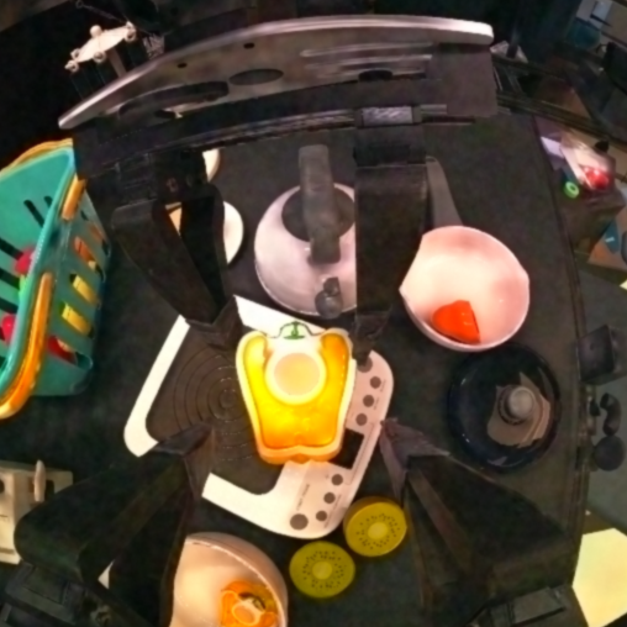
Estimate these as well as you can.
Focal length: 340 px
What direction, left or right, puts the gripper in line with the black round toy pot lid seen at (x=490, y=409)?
From the hand's current position, the black round toy pot lid seen at (x=490, y=409) is to the right.

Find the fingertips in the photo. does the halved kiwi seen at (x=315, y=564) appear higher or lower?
In the photo, the halved kiwi seen at (x=315, y=564) appears lower than the fingertips.

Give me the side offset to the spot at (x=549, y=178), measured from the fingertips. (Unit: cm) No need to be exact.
The lateral shift required before the jaws line up with the spot at (x=549, y=178) is 30 centimetres right.

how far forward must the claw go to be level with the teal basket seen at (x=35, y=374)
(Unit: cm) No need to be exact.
To be level with the teal basket seen at (x=35, y=374), the gripper must still advance 4 centimetres.

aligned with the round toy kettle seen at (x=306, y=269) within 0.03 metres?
yes

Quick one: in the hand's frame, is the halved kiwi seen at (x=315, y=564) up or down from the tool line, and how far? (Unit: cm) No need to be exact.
For the arm to point straight at the halved kiwi seen at (x=315, y=564), its up/down shift in gripper coordinates is 15 centimetres down.

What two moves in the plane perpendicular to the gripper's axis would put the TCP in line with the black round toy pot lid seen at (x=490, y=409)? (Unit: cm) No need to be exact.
The alignment correction needed for the black round toy pot lid seen at (x=490, y=409) in gripper coordinates is 14 centimetres right and 8 centimetres down.

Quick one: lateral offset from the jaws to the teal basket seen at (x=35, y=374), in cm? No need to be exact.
To line the gripper up with the teal basket seen at (x=35, y=374), it needs to move 18 centimetres left.

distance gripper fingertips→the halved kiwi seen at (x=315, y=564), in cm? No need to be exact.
The straight-line distance between the gripper tips and the halved kiwi seen at (x=315, y=564) is 15 centimetres.

